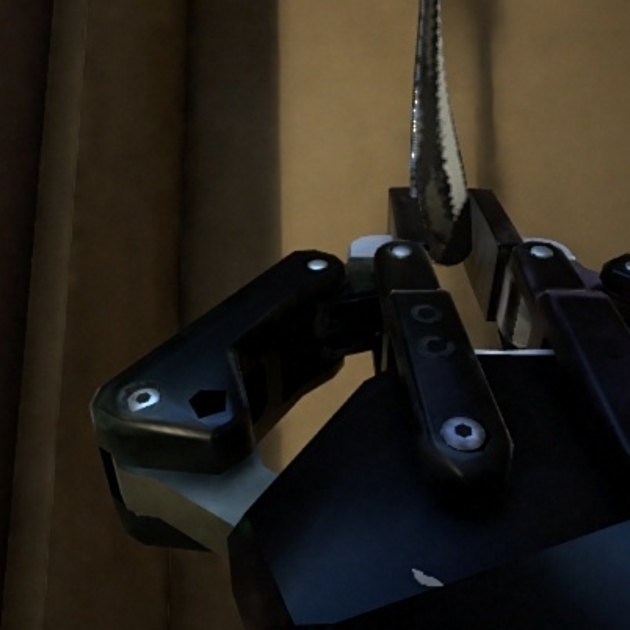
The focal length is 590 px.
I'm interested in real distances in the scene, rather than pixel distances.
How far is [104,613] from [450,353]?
135mm

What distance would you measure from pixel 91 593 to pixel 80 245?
9.0 centimetres

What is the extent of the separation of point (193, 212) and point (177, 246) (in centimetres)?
1.7

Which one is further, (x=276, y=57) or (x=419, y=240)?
(x=276, y=57)

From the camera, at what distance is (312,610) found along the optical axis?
6.6cm

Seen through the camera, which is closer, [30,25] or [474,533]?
[474,533]

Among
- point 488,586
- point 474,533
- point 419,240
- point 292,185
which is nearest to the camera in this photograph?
point 488,586

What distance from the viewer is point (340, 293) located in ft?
0.400

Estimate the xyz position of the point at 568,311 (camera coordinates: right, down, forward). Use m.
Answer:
(0.043, -0.001, 0.100)

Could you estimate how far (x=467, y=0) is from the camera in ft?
0.850

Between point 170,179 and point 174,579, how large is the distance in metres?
0.152

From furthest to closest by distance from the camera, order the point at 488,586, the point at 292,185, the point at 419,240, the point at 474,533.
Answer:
the point at 292,185
the point at 419,240
the point at 474,533
the point at 488,586

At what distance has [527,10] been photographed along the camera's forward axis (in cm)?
25.8

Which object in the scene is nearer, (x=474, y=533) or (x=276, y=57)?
(x=474, y=533)

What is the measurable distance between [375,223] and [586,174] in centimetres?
9.5

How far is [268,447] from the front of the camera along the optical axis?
0.240m

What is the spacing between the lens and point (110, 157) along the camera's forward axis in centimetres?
17.2

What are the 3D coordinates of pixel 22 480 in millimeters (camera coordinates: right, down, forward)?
(-65, 36, 141)

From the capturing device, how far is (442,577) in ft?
0.224

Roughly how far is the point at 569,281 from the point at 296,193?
0.509 feet

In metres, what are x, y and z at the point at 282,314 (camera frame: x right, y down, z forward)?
(-0.006, -0.001, 0.110)

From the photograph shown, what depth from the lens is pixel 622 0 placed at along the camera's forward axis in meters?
0.257

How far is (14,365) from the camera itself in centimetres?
14.1
